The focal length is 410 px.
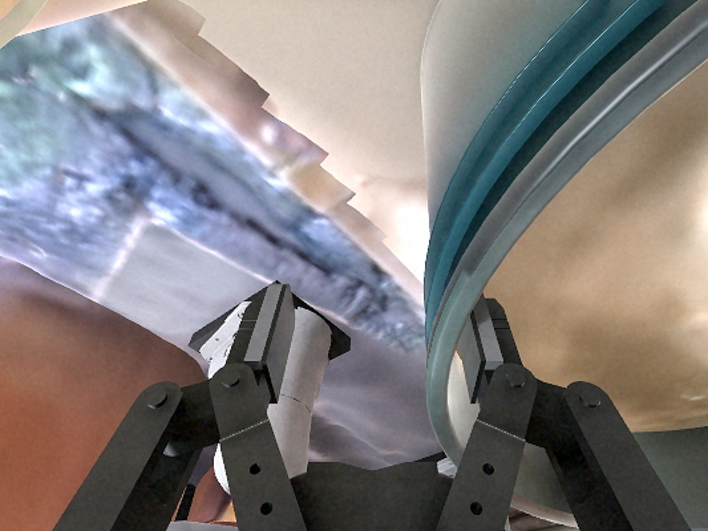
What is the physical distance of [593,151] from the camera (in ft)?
0.272

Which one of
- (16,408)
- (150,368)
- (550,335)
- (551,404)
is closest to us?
(551,404)

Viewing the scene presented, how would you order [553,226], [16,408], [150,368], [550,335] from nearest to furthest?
[553,226]
[550,335]
[16,408]
[150,368]

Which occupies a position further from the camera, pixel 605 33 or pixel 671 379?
pixel 671 379

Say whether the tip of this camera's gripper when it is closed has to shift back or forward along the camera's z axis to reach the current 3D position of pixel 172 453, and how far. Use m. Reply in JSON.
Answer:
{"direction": "back", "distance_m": 0.036}

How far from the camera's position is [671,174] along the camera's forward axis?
14.0 cm

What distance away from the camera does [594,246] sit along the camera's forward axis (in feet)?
0.535

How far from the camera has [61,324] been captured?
0.641 meters

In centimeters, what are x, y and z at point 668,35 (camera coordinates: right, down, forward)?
(5.7, -4.2, 7.2)

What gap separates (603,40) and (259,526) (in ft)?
0.428

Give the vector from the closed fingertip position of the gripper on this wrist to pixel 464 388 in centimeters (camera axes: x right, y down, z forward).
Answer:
(4.9, 4.9, 5.4)

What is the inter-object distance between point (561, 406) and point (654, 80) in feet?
0.268

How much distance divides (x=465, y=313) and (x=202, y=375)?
0.811 meters

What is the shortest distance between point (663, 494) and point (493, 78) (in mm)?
140

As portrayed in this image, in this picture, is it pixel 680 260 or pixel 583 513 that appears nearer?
pixel 583 513

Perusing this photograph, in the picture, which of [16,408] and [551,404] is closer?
[551,404]

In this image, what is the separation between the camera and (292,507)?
0.282 ft

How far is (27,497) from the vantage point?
0.515 m

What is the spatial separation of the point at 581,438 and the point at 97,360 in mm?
714

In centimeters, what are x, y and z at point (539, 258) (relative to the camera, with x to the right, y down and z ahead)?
(7.9, -0.3, 17.0)

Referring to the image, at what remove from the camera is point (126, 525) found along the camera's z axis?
0.095 m

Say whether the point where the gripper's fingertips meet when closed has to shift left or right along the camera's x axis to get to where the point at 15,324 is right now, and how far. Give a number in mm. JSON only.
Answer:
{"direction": "left", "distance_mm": 475}

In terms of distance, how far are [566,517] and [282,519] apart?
0.658ft

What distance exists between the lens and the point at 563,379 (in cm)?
22.0

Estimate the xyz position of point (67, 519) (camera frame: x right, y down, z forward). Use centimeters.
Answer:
(-6.0, 5.4, 9.2)

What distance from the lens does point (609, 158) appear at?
0.142 metres

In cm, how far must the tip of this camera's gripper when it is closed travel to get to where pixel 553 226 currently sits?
7.7
